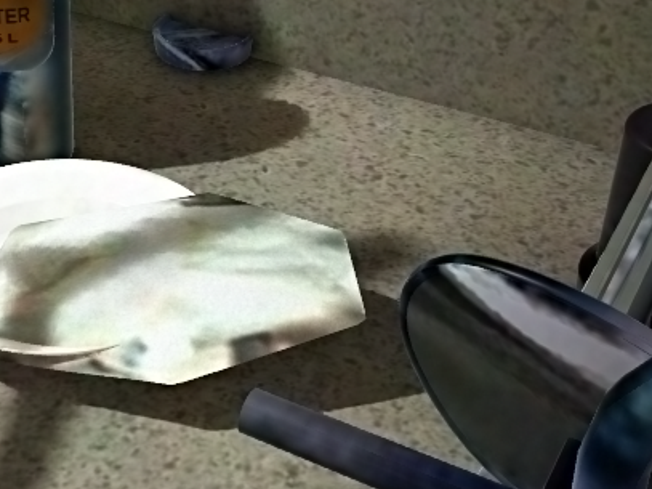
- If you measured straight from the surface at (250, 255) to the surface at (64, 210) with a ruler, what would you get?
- around 18 cm
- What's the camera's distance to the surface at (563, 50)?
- around 109 cm
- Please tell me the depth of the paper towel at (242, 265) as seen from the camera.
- around 85 cm
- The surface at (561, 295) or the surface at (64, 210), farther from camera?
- the surface at (64, 210)
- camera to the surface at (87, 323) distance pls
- around 81 cm
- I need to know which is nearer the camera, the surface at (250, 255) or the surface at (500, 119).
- the surface at (250, 255)
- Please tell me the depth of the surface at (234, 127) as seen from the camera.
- around 111 cm
